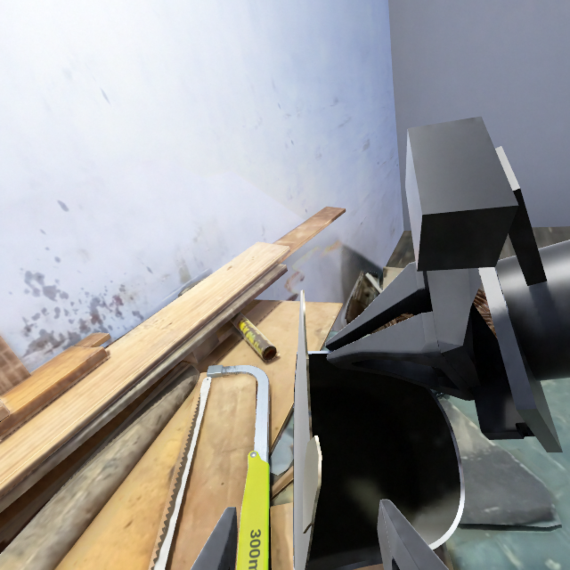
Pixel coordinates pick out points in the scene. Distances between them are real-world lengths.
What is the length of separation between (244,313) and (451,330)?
55.7cm

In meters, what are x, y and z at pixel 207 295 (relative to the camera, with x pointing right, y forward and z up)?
(-0.139, 0.603, -0.018)

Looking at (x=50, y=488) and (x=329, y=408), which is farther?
(x=50, y=488)

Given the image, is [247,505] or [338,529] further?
[247,505]

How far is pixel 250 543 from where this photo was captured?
29.0 cm

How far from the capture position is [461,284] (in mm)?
154

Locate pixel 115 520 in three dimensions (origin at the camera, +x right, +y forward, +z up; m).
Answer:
(-0.177, 0.353, -0.246)

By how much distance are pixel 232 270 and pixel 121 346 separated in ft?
0.833

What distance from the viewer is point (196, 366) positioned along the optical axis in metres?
0.557

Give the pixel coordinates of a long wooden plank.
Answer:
(193, 344)

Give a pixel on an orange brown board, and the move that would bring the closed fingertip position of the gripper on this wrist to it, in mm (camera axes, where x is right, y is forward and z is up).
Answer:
[55, 381], offset (-296, 312, -44)

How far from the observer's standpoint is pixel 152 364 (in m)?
0.466

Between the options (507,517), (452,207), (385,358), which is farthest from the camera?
(507,517)

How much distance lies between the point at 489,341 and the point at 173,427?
1.335ft

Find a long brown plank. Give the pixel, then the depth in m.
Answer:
[299, 236], 1.016 m

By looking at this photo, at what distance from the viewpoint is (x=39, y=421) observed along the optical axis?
15.50 inches

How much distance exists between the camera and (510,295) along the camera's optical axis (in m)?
0.138

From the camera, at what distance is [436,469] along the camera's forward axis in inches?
7.69

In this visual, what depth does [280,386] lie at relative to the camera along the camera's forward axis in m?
0.476

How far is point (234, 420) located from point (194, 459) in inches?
2.48

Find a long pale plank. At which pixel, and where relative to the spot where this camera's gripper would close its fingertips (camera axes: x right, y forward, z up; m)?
(115, 376), offset (-0.231, 0.332, -0.043)

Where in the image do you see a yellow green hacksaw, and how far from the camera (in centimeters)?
(254, 513), 31.3 centimeters
